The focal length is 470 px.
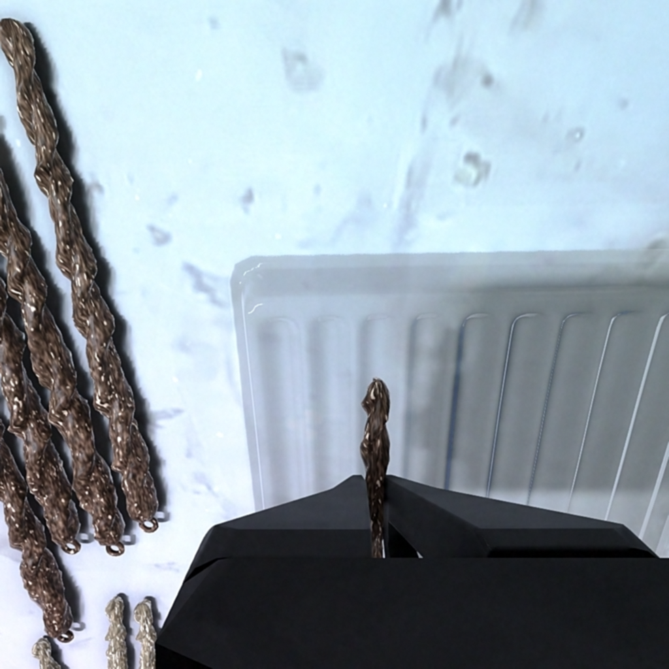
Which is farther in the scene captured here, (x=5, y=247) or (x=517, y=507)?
(x=5, y=247)

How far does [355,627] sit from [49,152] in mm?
129

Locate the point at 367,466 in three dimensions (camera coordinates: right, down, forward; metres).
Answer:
(0.008, 0.033, 0.118)

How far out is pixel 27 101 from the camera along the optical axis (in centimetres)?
11.5

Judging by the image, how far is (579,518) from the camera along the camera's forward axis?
0.058 metres

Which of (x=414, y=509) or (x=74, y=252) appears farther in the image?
(x=74, y=252)

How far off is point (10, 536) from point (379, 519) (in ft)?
0.449

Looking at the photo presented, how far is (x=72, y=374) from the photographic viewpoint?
14.7 centimetres

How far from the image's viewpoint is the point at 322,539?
5.0 centimetres

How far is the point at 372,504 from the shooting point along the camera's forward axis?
0.398ft

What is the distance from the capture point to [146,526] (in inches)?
6.71

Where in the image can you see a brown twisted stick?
[25, 274]

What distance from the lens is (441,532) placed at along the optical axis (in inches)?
2.60

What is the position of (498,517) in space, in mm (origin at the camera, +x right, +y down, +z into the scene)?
(21, 23, 59)

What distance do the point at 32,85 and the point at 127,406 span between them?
0.299 ft

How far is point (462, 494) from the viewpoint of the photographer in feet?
0.269

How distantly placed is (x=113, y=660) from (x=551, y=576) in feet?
0.737

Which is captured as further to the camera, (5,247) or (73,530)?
(73,530)
